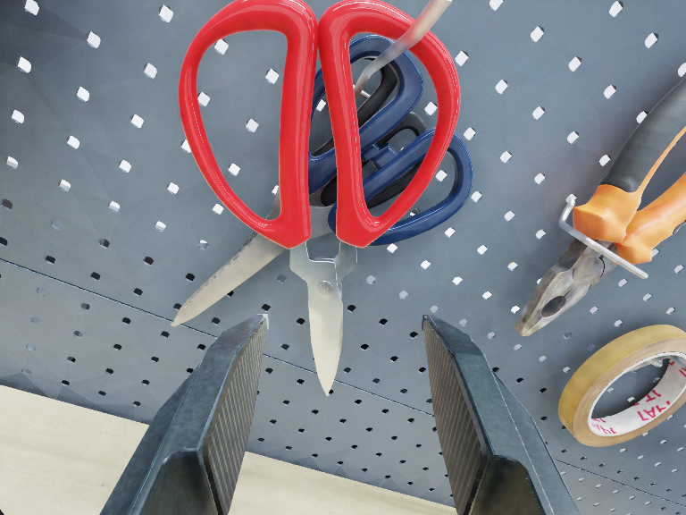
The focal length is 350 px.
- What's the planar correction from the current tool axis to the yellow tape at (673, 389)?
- right 250 mm and down 143 mm
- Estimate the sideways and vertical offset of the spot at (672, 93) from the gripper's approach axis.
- right 152 mm and up 60 mm
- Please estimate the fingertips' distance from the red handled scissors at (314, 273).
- 38 mm
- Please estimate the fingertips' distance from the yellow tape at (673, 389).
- 301 mm
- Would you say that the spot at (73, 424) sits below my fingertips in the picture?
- yes
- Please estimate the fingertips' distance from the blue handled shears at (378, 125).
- 83 mm
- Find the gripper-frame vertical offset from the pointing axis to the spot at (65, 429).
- down 146 mm
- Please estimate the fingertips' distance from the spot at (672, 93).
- 185 mm
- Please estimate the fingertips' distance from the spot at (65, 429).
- 246 mm
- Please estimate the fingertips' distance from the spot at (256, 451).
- 242 mm
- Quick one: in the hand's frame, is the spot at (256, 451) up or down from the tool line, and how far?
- down 216 mm
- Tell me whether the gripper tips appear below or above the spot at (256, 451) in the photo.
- above
